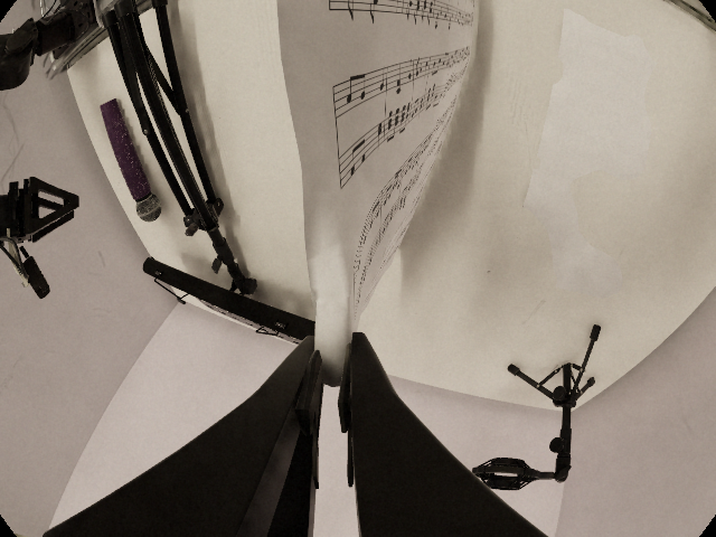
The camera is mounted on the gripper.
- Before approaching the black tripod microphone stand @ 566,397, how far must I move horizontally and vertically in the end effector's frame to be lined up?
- To line the gripper up with the black tripod microphone stand @ 566,397 in its own frame, it should move 31.2 cm right and 26.3 cm down.
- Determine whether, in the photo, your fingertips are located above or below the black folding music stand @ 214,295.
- The fingertips appear below the black folding music stand @ 214,295 in the photo.
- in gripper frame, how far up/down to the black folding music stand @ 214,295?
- The TCP, moving up or down in the tool frame to center on the black folding music stand @ 214,295, needs to go 18.3 cm down.
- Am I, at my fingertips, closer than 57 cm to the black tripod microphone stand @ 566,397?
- yes
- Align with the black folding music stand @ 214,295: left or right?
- In the photo, the black folding music stand @ 214,295 is found to the left of the gripper.
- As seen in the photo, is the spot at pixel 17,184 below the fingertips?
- No.
